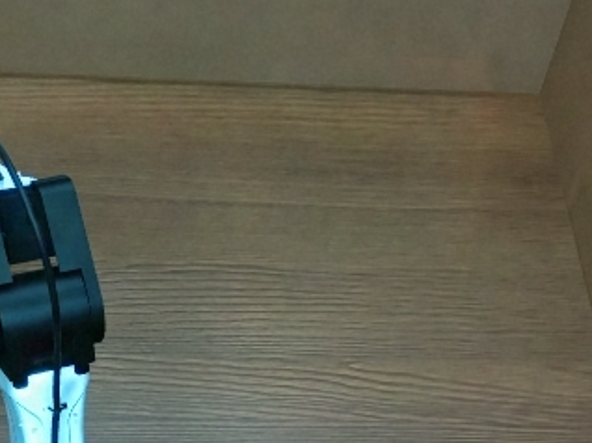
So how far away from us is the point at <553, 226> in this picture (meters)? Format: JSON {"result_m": 2.23}
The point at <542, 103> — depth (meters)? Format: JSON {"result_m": 2.35}
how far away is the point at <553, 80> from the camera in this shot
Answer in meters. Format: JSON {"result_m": 2.32}
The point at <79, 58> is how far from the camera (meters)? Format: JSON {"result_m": 2.26}
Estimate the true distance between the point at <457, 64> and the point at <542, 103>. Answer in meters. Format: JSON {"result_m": 0.11}
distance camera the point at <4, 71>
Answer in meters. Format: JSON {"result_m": 2.26}
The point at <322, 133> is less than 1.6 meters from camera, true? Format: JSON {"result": false}
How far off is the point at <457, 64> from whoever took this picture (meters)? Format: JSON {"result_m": 2.32}
